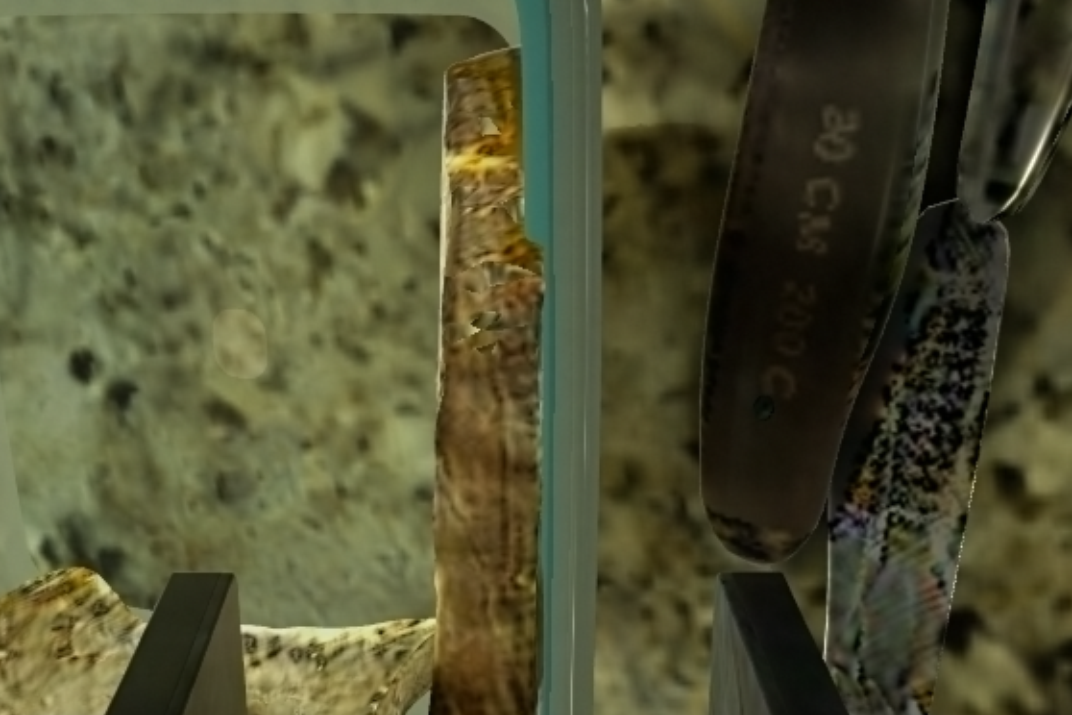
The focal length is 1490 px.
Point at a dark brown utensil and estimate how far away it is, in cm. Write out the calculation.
Position in the image: (834, 75)
Edges: (718, 232), (904, 269)
Span in the image = √((904 − 718)² + (269 − 232)²) = 190 px
Real span ≈ 2.6 cm
Depth = focal length × real span / span in the image = 1490 × 2.6 / 190 = 20.4 cm
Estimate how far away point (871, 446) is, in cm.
22.2
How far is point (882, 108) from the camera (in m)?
0.190
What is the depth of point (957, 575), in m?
0.226
